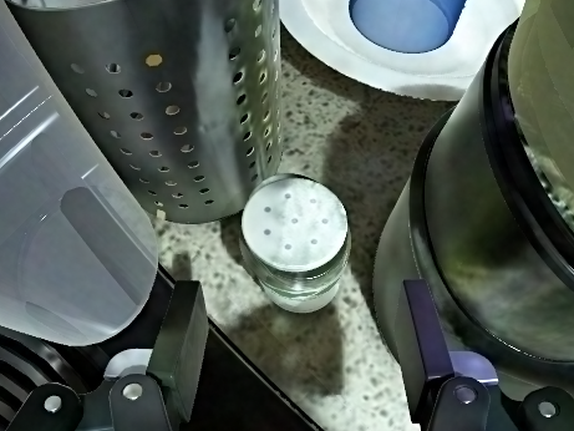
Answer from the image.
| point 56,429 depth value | 79 mm |
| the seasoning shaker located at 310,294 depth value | 197 mm |
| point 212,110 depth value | 184 mm |
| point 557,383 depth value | 159 mm |
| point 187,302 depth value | 118 mm |
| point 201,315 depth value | 126 mm |
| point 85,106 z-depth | 170 mm |
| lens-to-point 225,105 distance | 187 mm |
